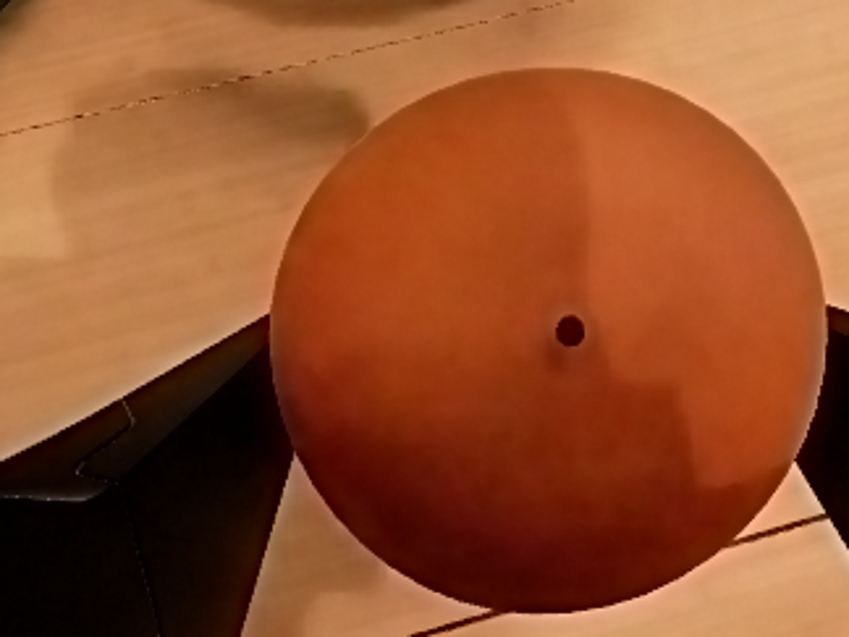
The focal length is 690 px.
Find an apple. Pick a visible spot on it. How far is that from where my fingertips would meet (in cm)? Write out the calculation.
Where the fingertips would meet: at (512, 332), depth ~ 11.0 cm
Apple: at (590, 310), depth ~ 7.1 cm
Ahead = object depth - fingertip depth = 7.1 - 11.0 = -3.9 cm
Right of the fingertips ~ 0.5 cm
Down from the fingertips ~ -0.8 cm
Straight-line distance = sqrt(ahead**2 + right**2 + down**2) = sqrt((-3.9)**2 + 0.5**2 + (-0.8)**2) = 4.0 cm
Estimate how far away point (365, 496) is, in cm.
7.2
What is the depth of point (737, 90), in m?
0.189
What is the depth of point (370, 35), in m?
0.188
